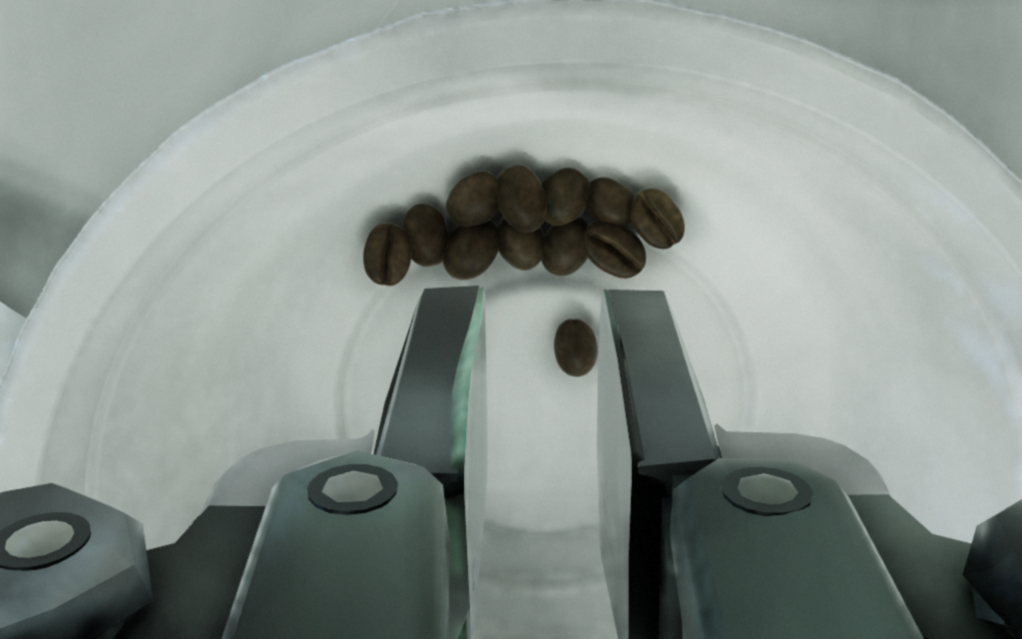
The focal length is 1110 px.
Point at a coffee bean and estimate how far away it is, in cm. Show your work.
Location: (569, 358)
Opposite edges: (575, 318), (575, 377)
Size in pixels = 377 - 318 = 59 px
Physical size ≈ 1.0 cm
Depth = focal length × physical size / size in pixels = 1110 × 1.0 / 59 = 18.8 cm
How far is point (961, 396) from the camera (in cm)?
16.5
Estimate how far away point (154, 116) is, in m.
0.180
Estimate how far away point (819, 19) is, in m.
0.177
